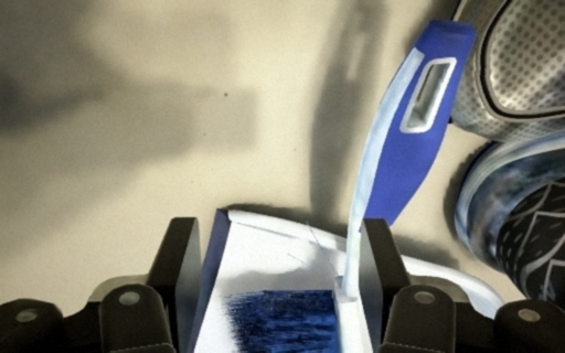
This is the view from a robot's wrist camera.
Q: When you look at this photo, can you tell me which of the two, the surface at column 434, row 170 or the surface at column 551, row 97, is positioned farther away from the camera that took it? Use a full sentence.
A: Between the surface at column 434, row 170 and the surface at column 551, row 97, the greater distance from the camera belongs to the surface at column 434, row 170.
Q: Please tell me the depth of the blue hand brush @ column 310, row 320 as seen from the camera. A rough figure will do. Use a full sentence.
A: Along the camera's viewing axis, the blue hand brush @ column 310, row 320 is 0.31 m out.
Q: What's the camera depth reading for the surface at column 488, row 20? A rough figure will do. Use a full sentence.
A: The estimated depth of the surface at column 488, row 20 from the camera is 0.26 m.
Q: Less than 0.4 m between the lens and the surface at column 112, row 82?
A: Yep.
Q: How far is the surface at column 332, row 128 from where the picture was taken? A rough figure will do. Use a full sentence.
A: From the lens, the surface at column 332, row 128 is about 0.32 m away.
